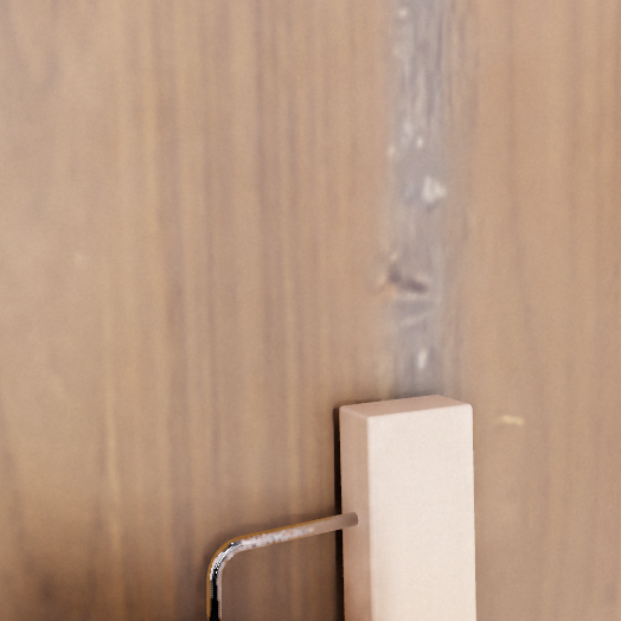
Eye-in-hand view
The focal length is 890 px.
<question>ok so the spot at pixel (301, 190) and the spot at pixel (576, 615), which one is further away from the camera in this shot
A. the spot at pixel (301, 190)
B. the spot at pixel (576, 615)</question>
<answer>B. the spot at pixel (576, 615)</answer>
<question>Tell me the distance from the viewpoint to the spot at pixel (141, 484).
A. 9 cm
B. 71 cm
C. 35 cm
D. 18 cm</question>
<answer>D. 18 cm</answer>
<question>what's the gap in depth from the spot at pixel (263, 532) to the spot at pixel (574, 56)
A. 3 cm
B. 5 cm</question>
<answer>B. 5 cm</answer>
